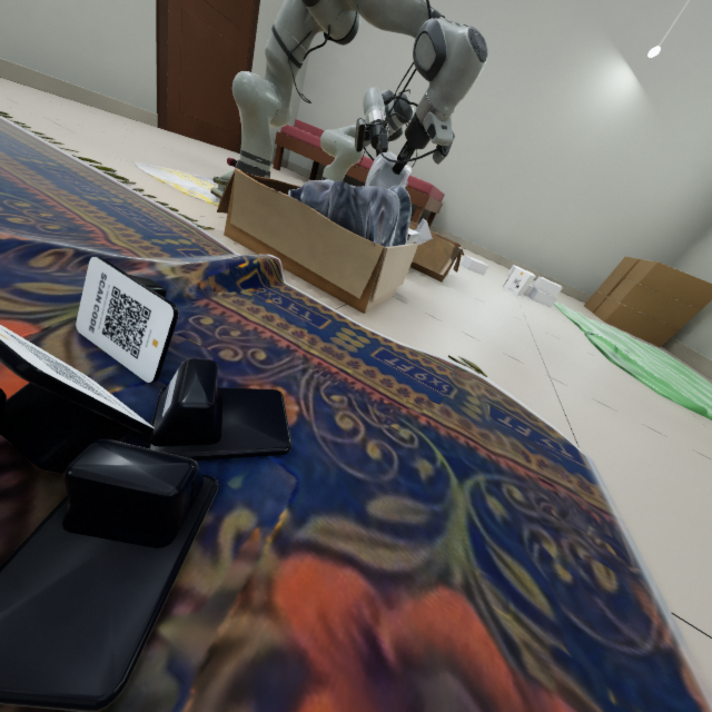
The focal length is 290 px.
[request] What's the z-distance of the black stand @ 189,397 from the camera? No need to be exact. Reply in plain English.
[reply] The distance from the camera to the black stand @ 189,397 comes out to 26 centimetres.
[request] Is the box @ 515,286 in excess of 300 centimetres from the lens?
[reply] no
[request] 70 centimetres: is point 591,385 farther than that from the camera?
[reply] yes
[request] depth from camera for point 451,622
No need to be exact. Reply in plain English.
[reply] The estimated depth of point 451,622 from the camera is 24 centimetres.
